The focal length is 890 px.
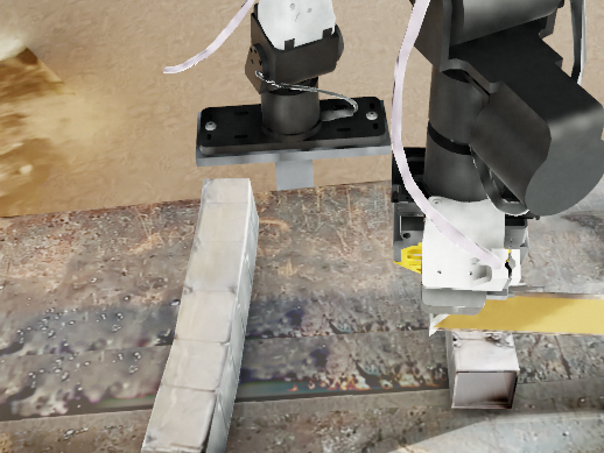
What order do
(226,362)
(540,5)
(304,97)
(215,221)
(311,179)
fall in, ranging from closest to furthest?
(540,5) < (226,362) < (215,221) < (304,97) < (311,179)

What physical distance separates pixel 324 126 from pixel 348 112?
30 mm

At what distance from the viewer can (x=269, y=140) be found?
0.955 m

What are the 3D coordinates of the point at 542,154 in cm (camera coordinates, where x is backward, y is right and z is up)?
(-49.9, 13.3, 4.0)

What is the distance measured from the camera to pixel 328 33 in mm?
848

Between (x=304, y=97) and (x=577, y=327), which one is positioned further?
(x=304, y=97)

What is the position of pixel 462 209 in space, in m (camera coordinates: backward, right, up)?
(-0.610, 0.109, 0.012)

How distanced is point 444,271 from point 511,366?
155 millimetres

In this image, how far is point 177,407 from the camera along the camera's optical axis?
67.5 centimetres

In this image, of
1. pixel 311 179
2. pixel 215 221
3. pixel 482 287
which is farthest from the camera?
pixel 311 179

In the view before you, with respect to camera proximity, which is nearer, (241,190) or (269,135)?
(241,190)

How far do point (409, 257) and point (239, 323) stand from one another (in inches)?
6.84

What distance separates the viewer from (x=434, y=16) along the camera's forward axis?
0.517 m

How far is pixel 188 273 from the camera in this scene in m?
0.775

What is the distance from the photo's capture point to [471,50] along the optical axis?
1.755ft

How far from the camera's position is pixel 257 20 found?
861 millimetres

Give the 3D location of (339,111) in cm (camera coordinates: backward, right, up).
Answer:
(-96.0, 4.0, 12.4)

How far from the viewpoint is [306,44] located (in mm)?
845

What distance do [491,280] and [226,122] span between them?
0.485 metres

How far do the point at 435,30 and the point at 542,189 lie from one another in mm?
110

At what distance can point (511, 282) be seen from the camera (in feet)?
1.855

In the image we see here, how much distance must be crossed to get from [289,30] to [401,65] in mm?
361

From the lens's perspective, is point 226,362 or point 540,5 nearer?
point 540,5
